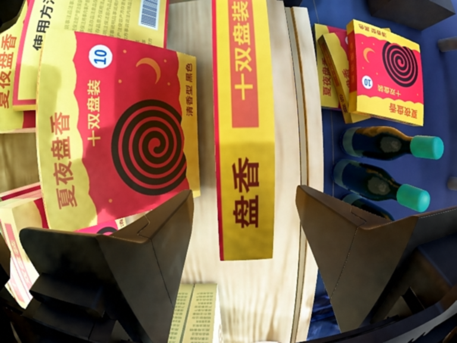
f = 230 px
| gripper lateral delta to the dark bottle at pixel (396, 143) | Right: 17 centimetres. |
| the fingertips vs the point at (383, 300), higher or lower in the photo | Higher. |
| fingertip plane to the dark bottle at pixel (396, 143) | 9 centimetres. |
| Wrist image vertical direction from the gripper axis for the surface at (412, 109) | Up. |
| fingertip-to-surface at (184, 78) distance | 13 centimetres. |
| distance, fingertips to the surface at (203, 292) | 17 centimetres. |
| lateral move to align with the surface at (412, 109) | Right: 26 centimetres. |
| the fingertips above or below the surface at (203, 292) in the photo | Above. |
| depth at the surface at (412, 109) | 25 centimetres. |
